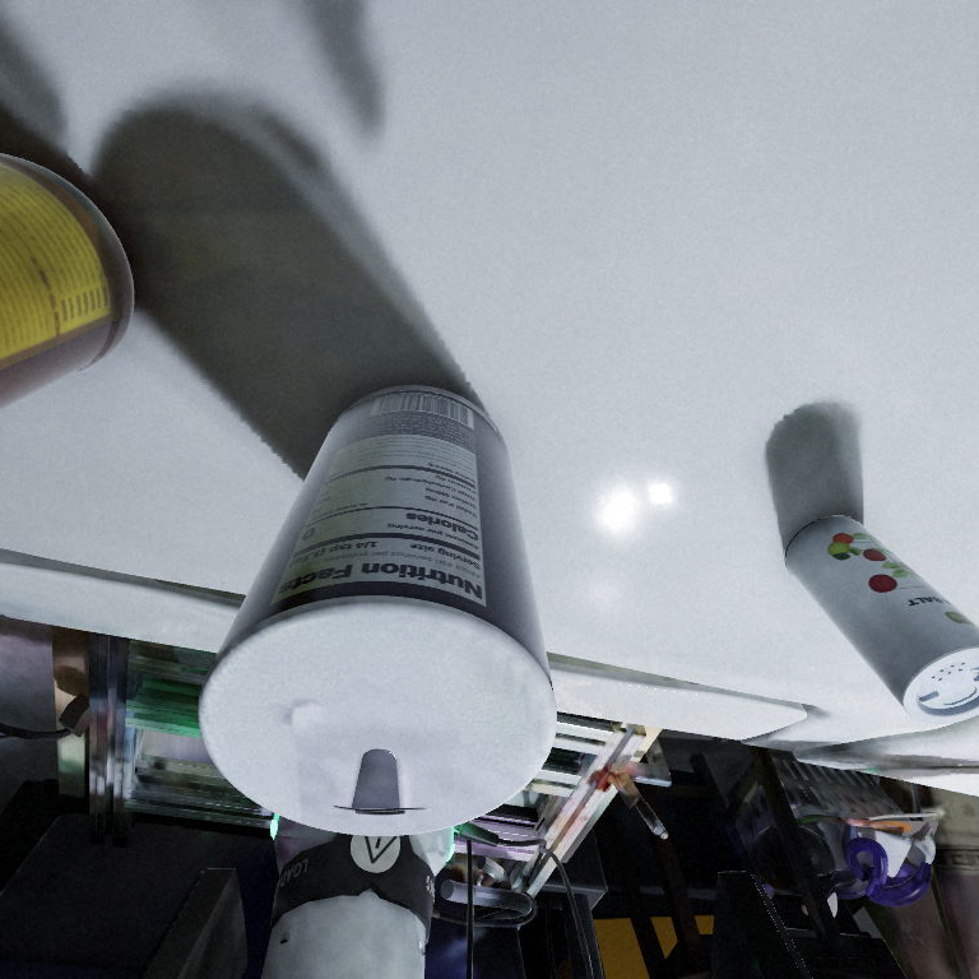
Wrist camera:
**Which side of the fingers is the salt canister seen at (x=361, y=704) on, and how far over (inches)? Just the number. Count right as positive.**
-1.1

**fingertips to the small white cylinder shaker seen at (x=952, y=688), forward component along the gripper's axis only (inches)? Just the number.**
3.7

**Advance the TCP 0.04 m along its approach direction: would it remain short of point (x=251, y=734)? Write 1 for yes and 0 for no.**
0

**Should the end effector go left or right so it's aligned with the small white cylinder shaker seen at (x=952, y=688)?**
right

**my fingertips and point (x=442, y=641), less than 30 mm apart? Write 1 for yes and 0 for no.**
0

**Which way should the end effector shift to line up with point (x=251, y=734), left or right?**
left

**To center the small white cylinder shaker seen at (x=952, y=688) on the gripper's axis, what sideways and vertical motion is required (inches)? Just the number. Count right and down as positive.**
(7.0, 1.1)

